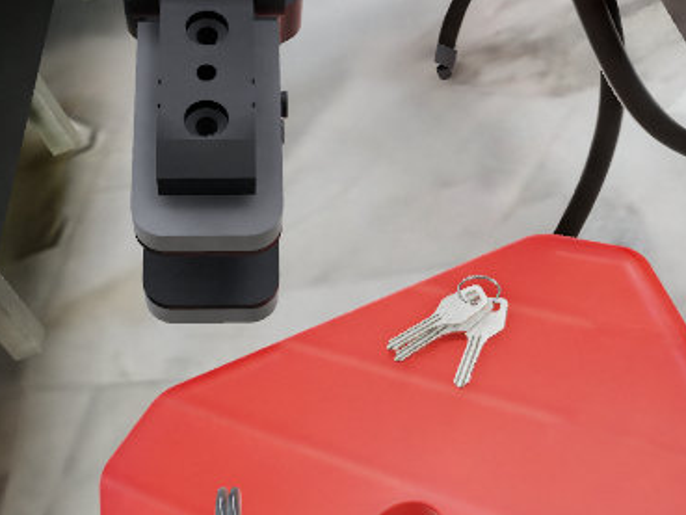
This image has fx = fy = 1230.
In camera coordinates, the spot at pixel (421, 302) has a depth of 59.0 centimeters.
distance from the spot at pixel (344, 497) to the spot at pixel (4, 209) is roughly 77.0 centimeters
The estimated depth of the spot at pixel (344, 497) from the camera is 52.7 centimeters.
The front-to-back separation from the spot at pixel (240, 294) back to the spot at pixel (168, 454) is 38.8 centimeters.
